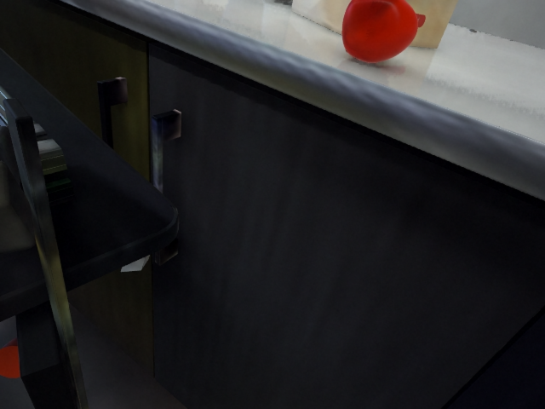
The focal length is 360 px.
Question: From where this photo was taken, how far away is the point at [270, 328]?
Answer: 18.8 inches

Question: Tell me the distance from the camera to the point at [57, 284].
Answer: 6.6 inches

Question: Estimate depth: the point at [293, 322].
Answer: 17.5 inches

